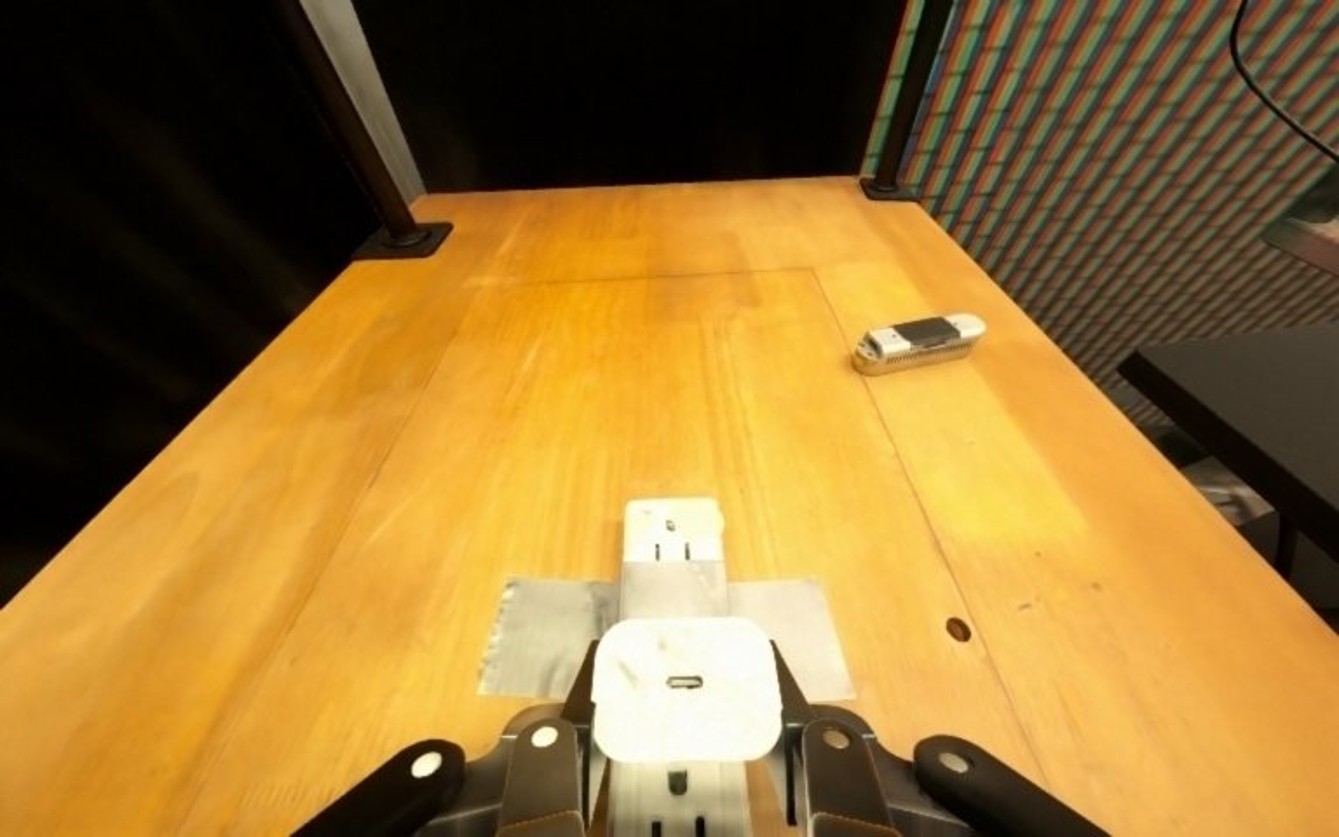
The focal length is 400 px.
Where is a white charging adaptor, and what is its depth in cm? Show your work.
Position in the image: (659, 714)
Opposite edges: (593, 692), (779, 687)
Size in the image = √((779 - 593)² + (692 - 687)²) = 186 px
Physical size ≈ 4.2 cm
Depth = focal length · physical size / size in the image = 400 · 4.2 / 186 = 9.0 cm
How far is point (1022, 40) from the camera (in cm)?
51.6
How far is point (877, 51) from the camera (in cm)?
44.6
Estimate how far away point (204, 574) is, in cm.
20.3
